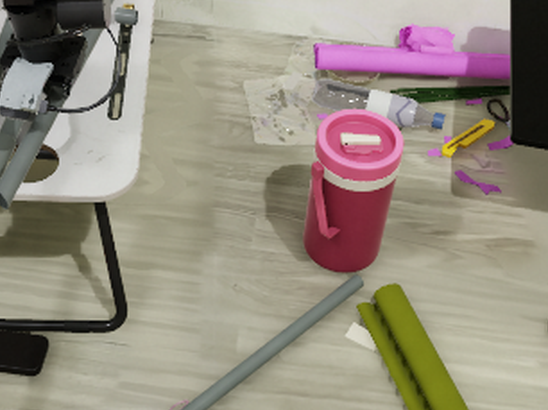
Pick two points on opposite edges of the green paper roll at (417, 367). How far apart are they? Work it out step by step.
True size ≈ 7.8 cm
Edge pixels: (394, 381), (439, 356)
Size in pixels = √((439 - 394)² + (381 - 356)²) = 51 px
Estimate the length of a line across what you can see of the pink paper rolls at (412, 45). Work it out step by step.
True size ≈ 10.1 cm
Edge pixels: (411, 73), (413, 25)
Size in pixels = √((413 - 411)² + (73 - 25)²) = 48 px
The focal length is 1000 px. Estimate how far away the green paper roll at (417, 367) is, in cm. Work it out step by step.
Depth = focal length · true size / size in pixels = 1000 · 7.8 / 51 = 152.9 cm
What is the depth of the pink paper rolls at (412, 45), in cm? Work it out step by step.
Depth = focal length · true size / size in pixels = 1000 · 10.1 / 48 = 210.4 cm
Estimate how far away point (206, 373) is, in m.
1.471
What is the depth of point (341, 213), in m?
1.534
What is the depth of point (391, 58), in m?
1.966
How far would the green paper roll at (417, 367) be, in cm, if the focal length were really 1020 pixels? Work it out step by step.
Depth = focal length · true size / size in pixels = 1020 · 7.8 / 51 = 156.0 cm
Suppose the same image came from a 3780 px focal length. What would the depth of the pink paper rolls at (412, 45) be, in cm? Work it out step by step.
Depth = focal length · true size / size in pixels = 3780 · 10.1 / 48 = 795.4 cm
